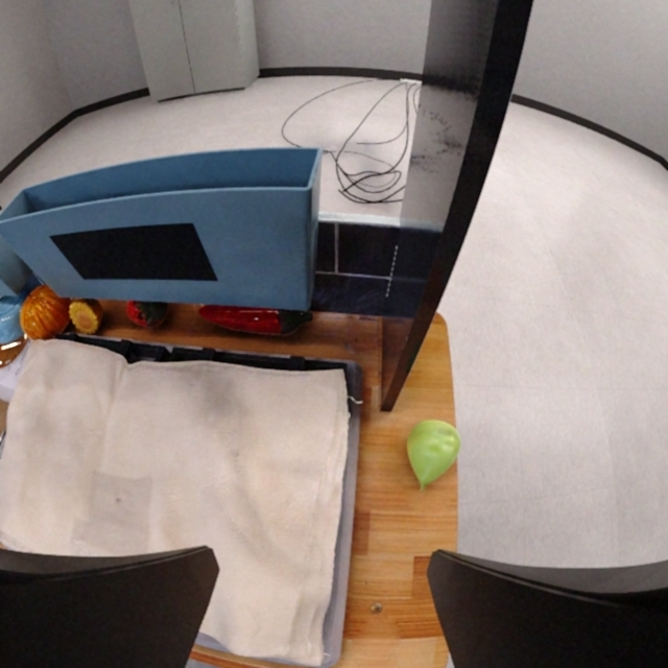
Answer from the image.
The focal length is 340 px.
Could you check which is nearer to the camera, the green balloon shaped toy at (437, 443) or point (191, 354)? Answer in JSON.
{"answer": "green balloon shaped toy at (437, 443)"}

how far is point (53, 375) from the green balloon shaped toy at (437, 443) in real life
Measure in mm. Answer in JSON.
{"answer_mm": 294}

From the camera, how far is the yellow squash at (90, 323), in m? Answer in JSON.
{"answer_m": 0.265}

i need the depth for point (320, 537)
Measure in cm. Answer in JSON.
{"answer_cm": 16.6}

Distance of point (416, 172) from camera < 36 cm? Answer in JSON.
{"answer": true}

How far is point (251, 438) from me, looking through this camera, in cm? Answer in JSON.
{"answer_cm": 19.1}

